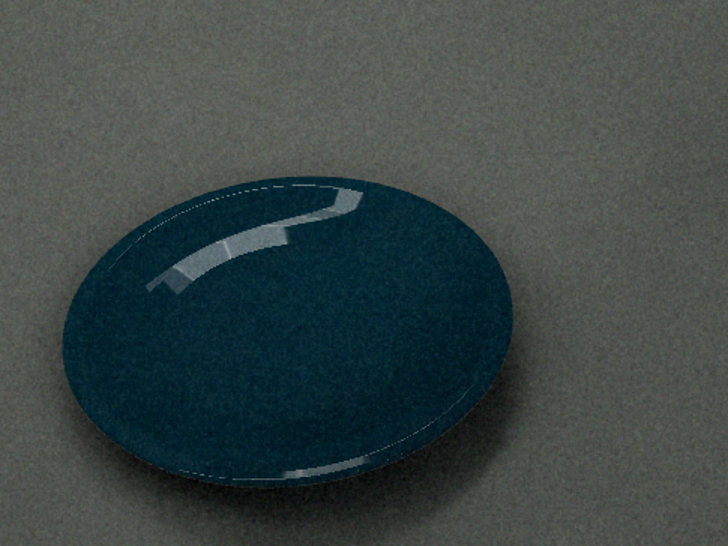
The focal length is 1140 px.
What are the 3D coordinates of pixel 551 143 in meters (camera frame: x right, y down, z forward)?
(0.053, -0.037, 0.323)

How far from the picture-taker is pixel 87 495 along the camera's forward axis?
9.10 inches

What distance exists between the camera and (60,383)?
0.831ft

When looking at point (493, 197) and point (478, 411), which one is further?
point (493, 197)

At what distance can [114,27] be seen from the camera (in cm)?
36.5

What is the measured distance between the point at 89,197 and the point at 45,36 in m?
0.085

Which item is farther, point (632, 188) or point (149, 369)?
point (632, 188)

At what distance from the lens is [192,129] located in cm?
32.5

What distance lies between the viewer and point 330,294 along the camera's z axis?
0.877ft

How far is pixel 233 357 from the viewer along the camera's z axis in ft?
0.830

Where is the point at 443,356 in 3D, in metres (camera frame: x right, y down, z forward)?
(0.017, 0.018, 0.246)

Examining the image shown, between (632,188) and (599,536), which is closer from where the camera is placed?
(599,536)

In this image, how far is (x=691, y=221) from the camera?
0.980 feet

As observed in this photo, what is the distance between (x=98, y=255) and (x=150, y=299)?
0.087 feet

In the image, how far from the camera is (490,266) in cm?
26.1

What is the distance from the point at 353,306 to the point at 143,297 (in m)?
0.049

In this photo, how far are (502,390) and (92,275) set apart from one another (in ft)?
0.322
